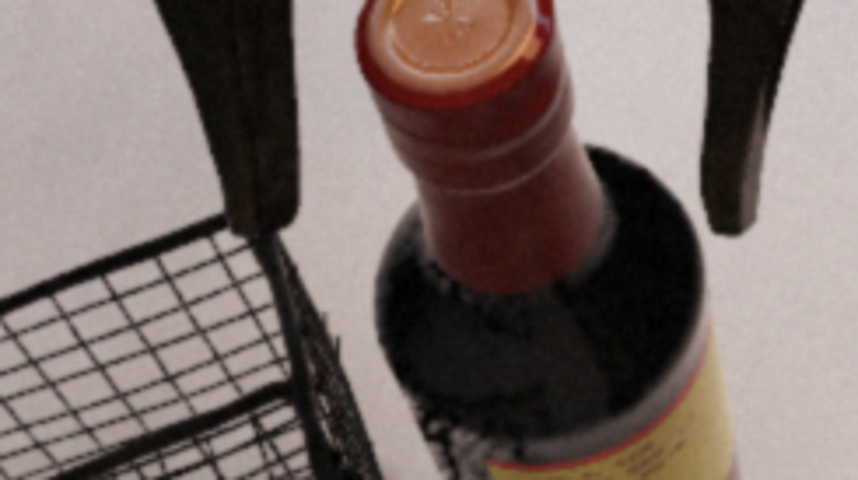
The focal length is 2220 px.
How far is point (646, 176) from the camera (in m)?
0.410
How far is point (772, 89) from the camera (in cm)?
36.7
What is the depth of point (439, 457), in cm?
43.9
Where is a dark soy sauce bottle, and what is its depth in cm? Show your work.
Pixel: (586, 450)
Opposite edges: (385, 359), (710, 297)
Apparent span = √((710 − 385)² + (359 − 297)²) = 331 px
Actual span ≈ 6.0 cm
Depth = focal length × actual span / apparent span = 2220 × 6.0 / 331 = 40.2 cm
